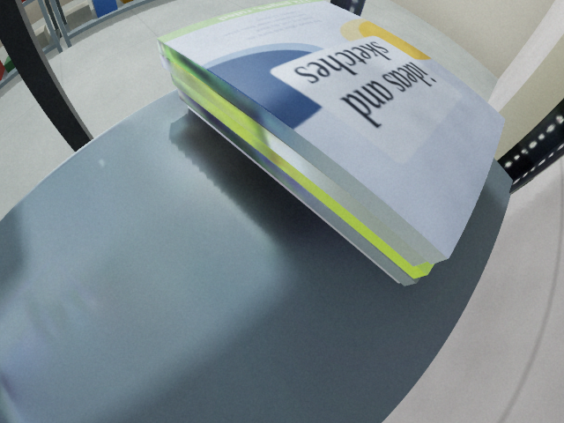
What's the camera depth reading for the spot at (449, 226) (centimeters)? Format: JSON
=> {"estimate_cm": 12.3}
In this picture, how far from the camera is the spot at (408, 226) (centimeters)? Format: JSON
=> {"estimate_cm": 12.4}
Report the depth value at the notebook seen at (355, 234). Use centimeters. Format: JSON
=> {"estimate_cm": 17.3}
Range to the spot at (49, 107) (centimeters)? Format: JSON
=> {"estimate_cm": 26.8}
